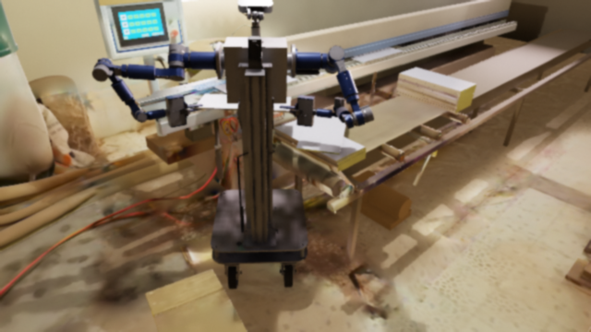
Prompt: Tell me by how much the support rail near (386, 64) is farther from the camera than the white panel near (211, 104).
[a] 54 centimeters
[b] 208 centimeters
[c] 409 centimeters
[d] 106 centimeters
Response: d

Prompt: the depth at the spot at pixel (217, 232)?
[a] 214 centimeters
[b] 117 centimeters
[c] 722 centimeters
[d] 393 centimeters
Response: a

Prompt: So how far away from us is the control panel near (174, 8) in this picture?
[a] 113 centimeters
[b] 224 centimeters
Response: b

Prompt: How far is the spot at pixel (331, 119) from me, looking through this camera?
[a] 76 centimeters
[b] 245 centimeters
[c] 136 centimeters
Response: b

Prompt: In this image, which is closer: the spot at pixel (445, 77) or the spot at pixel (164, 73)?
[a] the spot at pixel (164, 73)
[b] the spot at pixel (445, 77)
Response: a

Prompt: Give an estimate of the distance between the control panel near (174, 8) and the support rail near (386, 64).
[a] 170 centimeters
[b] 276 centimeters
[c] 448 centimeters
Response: a

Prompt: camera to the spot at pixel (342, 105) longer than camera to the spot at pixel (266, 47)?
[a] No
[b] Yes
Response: b

